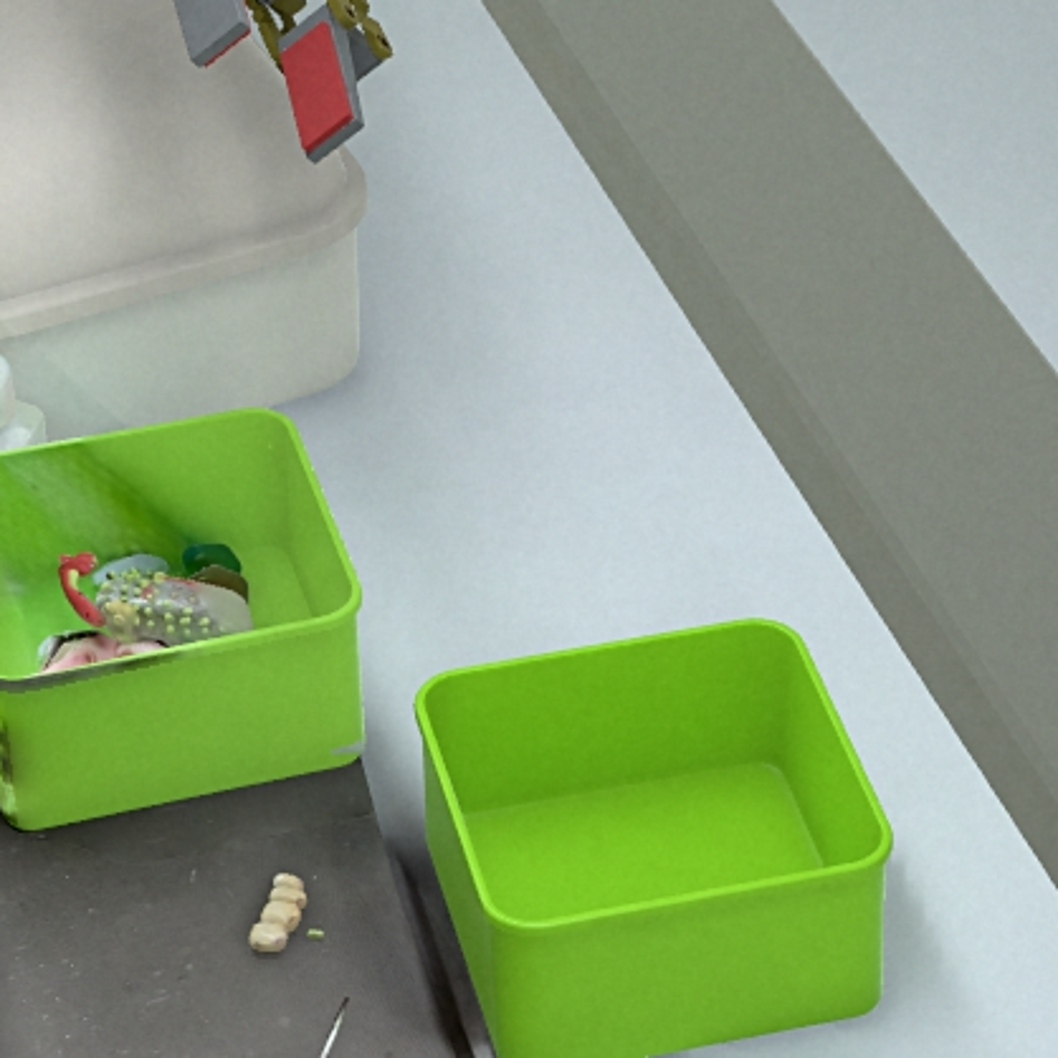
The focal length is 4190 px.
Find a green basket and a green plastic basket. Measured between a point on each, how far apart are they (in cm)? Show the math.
Green basket: pixel (707, 818), depth ≈ 145.7 cm
Green plastic basket: pixel (216, 730), depth ≈ 145.7 cm
Offset across the image ≈ 17.4 cm
Depth offset = 145.7 - 145.7 = 0.0 cm
Total distance = √(offset across the image² + depth offset²) = √(17.4² + 0.0²) = 17.4 cm
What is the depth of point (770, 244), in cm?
84.7
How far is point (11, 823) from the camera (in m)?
1.46
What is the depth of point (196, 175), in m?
1.61
